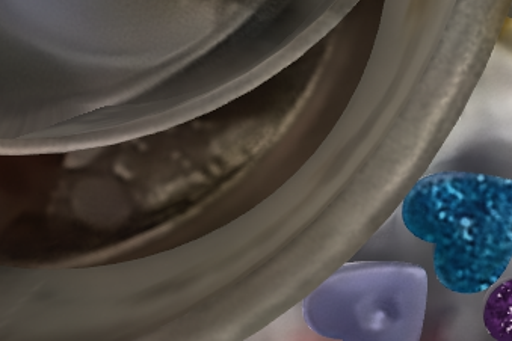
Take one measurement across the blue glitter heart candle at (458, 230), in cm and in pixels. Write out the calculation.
Real size ≈ 3.5 cm
Edge pixels: (444, 286), (473, 172)
Size in the image = sqrt((473 - 444)^2 + (286 - 172)^2) = 118 px
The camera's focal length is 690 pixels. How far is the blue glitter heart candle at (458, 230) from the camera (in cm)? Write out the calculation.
Distance = focal length * real size / size in the image = 690 * 3.5 / 118 = 20.5 cm
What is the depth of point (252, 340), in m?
0.21
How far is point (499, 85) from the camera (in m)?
0.20
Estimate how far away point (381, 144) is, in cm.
7.9
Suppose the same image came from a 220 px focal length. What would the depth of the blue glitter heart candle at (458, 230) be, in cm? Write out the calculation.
Distance = focal length * real size / size in the image = 220 * 3.5 / 118 = 6.5 cm
